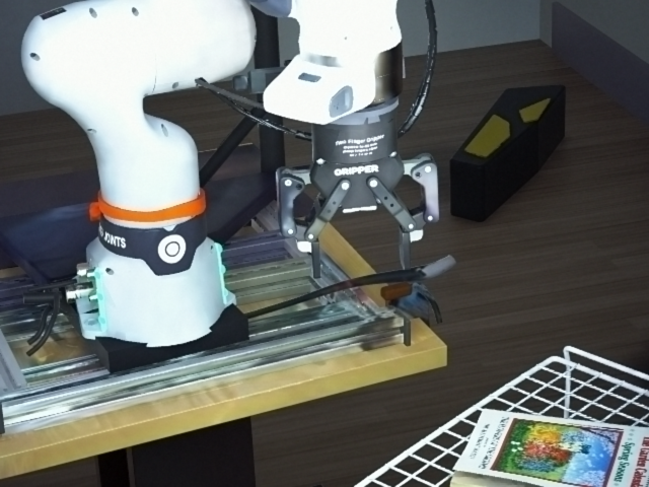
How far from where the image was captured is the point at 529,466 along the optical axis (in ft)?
5.04

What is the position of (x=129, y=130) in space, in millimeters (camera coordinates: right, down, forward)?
(-208, -120, 1796)

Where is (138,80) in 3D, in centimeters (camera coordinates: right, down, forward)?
(-19.6, -17.2, 178.0)

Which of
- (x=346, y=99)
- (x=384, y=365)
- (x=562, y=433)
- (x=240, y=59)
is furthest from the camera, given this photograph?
(x=384, y=365)

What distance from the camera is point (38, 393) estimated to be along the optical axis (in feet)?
6.12

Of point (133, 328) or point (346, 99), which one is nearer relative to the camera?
point (346, 99)

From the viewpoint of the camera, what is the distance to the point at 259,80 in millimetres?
1515

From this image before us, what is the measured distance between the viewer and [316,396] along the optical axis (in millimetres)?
1955

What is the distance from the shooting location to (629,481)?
4.948 ft

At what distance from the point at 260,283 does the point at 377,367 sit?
0.729 ft

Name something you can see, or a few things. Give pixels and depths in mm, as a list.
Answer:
- white wire shelf (509, 385): 1690 mm

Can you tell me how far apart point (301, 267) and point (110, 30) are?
49.8 cm

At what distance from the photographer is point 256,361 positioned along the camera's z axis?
1954 mm

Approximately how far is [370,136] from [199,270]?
510 mm

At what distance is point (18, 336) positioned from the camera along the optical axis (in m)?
2.03

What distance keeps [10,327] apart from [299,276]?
14.55 inches

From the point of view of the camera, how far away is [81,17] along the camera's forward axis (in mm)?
1756

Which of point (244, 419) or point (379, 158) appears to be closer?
point (379, 158)
